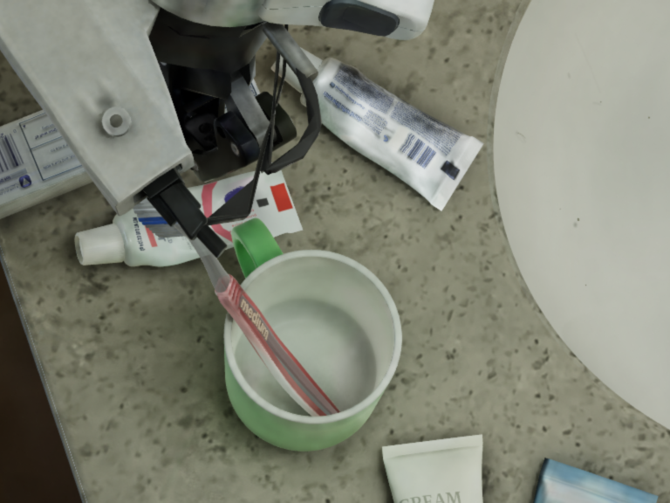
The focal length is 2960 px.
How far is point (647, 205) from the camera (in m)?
1.511
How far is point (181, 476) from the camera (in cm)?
133.2
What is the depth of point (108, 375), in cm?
134.0
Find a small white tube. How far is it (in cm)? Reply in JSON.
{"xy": [423, 142], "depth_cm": 137.1}
